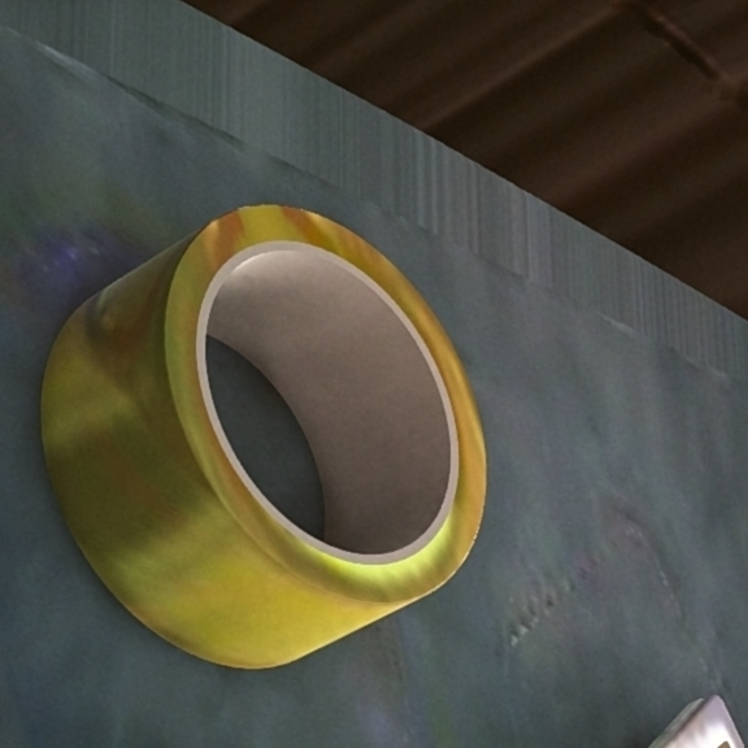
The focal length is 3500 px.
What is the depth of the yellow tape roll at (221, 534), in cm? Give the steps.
Real size ≈ 11.5 cm
Edge pixels: (167, 249), (357, 629)
Size in the image = √((357 − 167)² + (629 − 249)²) = 425 px
Depth = focal length × real size / size in the image = 3500 × 11.5 / 425 = 94.7 cm
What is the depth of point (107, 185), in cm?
101.4
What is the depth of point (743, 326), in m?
1.211
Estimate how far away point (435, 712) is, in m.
1.026
